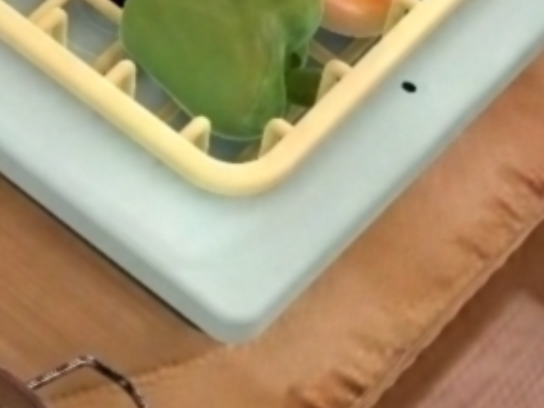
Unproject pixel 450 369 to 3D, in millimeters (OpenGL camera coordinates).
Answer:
(53, -49, -815)

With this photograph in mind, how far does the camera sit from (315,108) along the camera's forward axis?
2.410 feet

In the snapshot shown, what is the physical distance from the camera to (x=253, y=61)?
0.752 meters

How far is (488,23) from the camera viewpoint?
30.04 inches

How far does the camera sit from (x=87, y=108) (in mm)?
735

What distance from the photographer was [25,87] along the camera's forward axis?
736 mm

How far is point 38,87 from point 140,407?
0.297 ft

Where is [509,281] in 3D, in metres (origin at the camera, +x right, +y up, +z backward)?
(0.072, -0.023, -0.833)

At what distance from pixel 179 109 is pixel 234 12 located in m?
0.047

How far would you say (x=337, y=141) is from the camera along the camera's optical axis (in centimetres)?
73.8

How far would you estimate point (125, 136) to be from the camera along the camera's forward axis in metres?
0.731

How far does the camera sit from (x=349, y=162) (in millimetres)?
735

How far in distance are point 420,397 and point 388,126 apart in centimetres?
10.3
